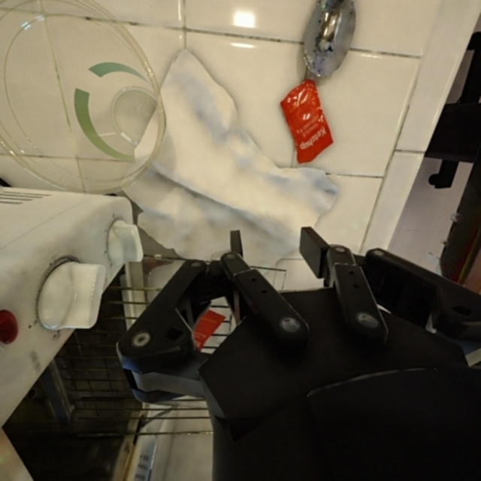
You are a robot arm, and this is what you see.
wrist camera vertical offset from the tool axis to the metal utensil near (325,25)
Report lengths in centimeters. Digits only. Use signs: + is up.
16
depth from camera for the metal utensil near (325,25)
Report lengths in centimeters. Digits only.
20
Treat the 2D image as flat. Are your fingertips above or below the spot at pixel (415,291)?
above
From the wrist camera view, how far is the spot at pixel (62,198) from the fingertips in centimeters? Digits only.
17
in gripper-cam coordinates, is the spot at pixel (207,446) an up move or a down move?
down
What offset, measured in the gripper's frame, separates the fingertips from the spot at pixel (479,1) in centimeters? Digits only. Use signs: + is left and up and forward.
[-19, 18, 10]
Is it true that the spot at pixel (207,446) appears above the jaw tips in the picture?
no
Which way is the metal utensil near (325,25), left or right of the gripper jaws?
right
